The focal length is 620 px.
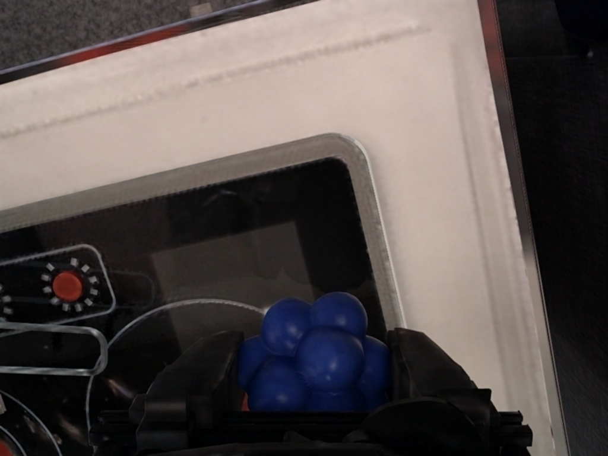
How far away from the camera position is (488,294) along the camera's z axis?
0.784 feet

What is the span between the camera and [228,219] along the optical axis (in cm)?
23.2

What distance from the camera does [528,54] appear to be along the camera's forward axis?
1.417 ft

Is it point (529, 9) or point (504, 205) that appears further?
point (529, 9)

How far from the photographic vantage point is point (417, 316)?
243 millimetres

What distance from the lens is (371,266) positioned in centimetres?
23.4

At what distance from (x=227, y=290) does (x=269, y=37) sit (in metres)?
0.095

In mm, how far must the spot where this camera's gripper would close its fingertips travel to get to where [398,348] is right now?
31

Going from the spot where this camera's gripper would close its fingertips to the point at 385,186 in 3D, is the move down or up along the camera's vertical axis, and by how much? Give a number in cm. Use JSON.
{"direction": "up", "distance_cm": 5.5}

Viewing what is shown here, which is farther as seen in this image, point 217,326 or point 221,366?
point 217,326

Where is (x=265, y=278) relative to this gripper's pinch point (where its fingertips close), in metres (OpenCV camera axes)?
(-0.016, -0.021, 0.050)

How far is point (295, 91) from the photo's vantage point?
0.733 ft

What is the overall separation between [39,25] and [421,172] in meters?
0.780

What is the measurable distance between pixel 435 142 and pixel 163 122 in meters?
0.100

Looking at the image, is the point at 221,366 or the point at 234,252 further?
the point at 234,252

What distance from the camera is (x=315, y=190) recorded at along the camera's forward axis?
22.8 centimetres

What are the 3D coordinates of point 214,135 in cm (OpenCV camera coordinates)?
(-3.3, -3.4, 22.9)

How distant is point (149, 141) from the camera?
23.1 centimetres

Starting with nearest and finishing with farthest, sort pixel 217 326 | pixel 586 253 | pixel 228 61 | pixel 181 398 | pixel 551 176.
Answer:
pixel 181 398, pixel 228 61, pixel 217 326, pixel 586 253, pixel 551 176

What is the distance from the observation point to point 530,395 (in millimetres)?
249

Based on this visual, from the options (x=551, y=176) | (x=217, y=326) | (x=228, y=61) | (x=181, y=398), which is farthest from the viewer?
(x=551, y=176)

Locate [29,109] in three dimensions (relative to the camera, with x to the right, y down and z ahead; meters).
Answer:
(-0.101, -0.044, 0.230)

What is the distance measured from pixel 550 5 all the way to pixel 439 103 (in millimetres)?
199

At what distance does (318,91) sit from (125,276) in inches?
4.02

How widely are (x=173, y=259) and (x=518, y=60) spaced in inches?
13.12

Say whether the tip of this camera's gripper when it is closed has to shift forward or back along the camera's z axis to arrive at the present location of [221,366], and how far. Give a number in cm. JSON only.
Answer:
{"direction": "back", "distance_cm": 3.2}

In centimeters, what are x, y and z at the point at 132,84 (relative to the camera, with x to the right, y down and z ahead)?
(-6.2, -5.2, 22.6)
